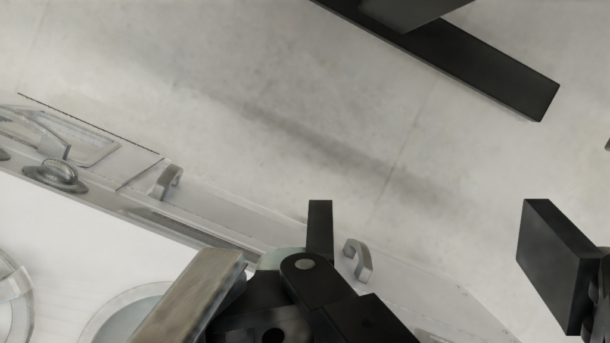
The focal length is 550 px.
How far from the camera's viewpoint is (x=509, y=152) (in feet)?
3.067

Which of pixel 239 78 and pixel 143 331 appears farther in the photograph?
pixel 239 78

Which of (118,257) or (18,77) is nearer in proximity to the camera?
(118,257)

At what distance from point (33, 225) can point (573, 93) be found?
848 millimetres

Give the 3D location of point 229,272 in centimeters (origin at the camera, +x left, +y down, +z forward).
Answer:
(1.5, 2.1, 11.2)

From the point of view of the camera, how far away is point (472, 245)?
37.48 inches

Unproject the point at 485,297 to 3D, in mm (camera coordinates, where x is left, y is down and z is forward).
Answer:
(-317, 222, 967)

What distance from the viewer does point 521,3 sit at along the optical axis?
2.961 ft

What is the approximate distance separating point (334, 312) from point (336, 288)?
15mm

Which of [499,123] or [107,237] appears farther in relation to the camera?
[499,123]

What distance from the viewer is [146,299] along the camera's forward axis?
1.627ft

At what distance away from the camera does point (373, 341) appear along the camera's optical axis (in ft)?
0.296

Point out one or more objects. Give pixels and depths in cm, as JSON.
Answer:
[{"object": "toy oven knob", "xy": [56, 168], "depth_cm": 49.1}]

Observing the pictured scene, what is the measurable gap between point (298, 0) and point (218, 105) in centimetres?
20.9

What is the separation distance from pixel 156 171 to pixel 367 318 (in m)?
0.655

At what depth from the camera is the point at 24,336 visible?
45.4 cm

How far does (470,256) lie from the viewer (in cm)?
95.5

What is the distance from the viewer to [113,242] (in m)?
0.457
